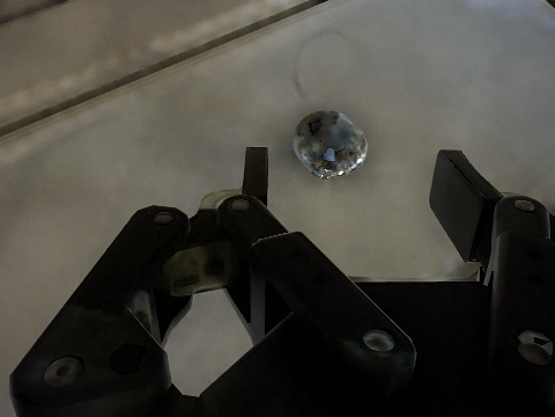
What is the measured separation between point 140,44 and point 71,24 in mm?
36

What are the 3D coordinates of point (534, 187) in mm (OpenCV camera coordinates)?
(114, -9, 218)

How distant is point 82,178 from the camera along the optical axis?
0.207m

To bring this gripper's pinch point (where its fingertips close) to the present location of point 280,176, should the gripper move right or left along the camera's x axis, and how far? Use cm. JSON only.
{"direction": "left", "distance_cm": 2.3}

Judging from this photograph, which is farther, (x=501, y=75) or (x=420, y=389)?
(x=501, y=75)

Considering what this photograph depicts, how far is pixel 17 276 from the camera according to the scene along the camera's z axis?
18.8cm

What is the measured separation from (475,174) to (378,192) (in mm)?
68

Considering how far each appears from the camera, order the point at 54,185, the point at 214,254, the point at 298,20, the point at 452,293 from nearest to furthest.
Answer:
the point at 452,293 < the point at 214,254 < the point at 54,185 < the point at 298,20

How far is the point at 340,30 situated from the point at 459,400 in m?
0.211

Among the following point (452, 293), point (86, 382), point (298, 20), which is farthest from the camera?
point (298, 20)

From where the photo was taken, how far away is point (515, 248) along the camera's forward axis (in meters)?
0.101

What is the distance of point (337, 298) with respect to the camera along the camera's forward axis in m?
0.086

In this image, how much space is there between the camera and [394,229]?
0.206 m

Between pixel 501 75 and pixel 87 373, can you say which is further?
pixel 501 75

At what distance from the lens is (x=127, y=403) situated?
0.247 ft

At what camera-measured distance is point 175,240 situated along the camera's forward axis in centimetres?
11.2

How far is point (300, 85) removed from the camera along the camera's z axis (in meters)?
0.234

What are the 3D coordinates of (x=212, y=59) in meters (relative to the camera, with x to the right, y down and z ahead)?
(-0.032, -0.072, 0.238)

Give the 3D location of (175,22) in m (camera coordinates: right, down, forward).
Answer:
(-0.051, -0.093, 0.246)

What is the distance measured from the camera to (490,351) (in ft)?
0.262

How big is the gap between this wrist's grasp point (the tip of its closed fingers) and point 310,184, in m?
0.041

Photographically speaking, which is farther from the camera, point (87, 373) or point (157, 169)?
point (157, 169)

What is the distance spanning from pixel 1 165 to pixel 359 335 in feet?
0.614

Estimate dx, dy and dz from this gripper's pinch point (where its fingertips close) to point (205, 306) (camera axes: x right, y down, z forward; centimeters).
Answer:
(-5.2, 5.1, 1.5)

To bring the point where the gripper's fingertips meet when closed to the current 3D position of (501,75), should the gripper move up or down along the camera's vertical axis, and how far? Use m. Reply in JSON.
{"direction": "up", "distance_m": 0.052}

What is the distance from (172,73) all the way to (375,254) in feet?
0.413
